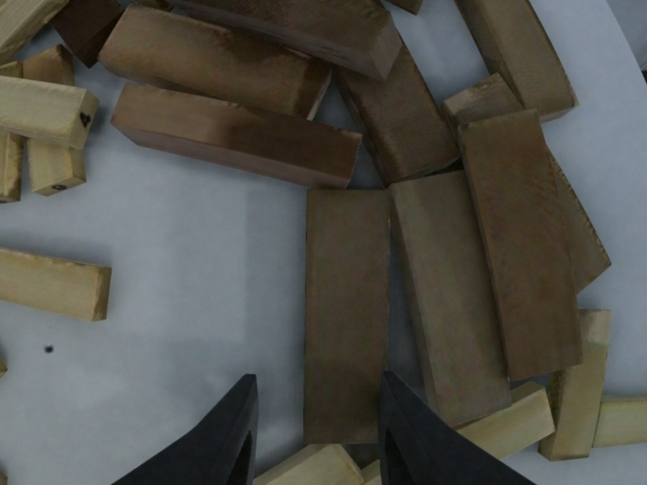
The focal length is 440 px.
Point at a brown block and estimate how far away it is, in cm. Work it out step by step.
Pixel: (361, 239)
Endpoints: (344, 443), (348, 189)
Span in pixels = sqrt((348 - 344)**2 + (443 - 189)**2) = 254 px
Real span ~ 7.0 cm
Depth = focal length * real span / span in pixels = 440 * 7.0 / 254 = 12.1 cm
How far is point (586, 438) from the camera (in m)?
0.12
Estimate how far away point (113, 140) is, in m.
0.13
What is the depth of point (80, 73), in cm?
12.9
